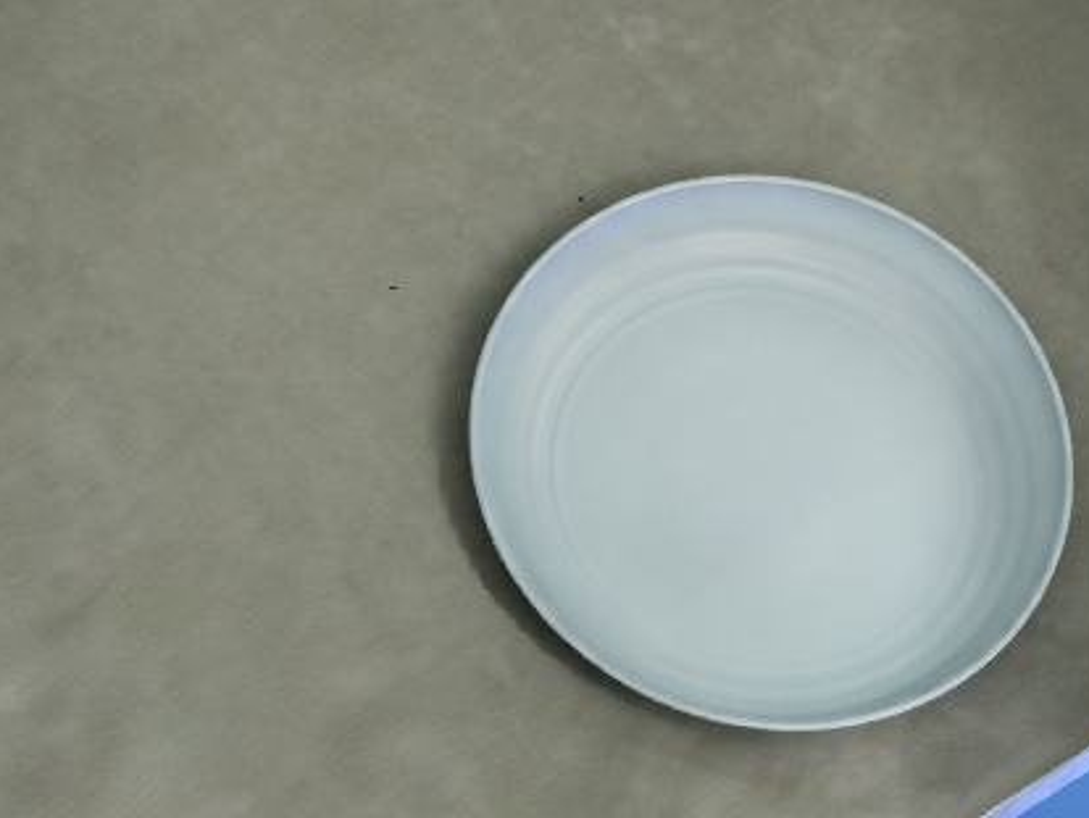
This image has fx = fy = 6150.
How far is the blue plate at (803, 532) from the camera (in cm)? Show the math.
True span ≈ 19.5 cm
Edges: (497, 316), (1043, 589)
Span in pixels = √((1043 − 497)² + (589 − 316)²) = 610 px
Distance = focal length × true span / span in pixels = 6150 × 19.5 / 610 = 196.6 cm
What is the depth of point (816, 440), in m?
1.985
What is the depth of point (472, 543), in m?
1.953
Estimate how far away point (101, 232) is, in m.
1.979
